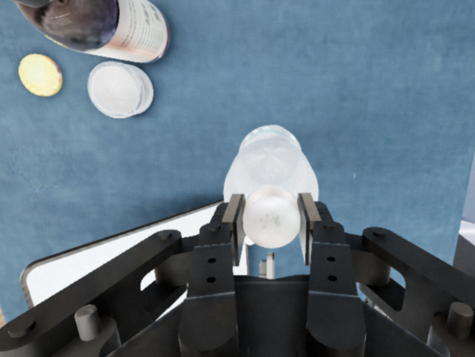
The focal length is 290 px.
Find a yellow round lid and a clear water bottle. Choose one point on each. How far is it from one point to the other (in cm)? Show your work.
Yellow round lid: at (44, 76), depth ≈ 34.8 cm
Clear water bottle: at (262, 153), depth ≈ 17.2 cm
Difference across the image ≈ 28.7 cm
Depth difference = 34.8 - 17.2 = 17.6 cm
Distance = √(difference across the image² + depth difference²) = √(28.7² + 17.6²) = 33.7 cm
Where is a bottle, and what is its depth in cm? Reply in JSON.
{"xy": [77, 25], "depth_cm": 19.9}
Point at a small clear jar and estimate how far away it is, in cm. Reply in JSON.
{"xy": [149, 89], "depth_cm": 34.5}
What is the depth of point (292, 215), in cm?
14.6
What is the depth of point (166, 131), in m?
0.375
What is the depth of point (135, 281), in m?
0.091
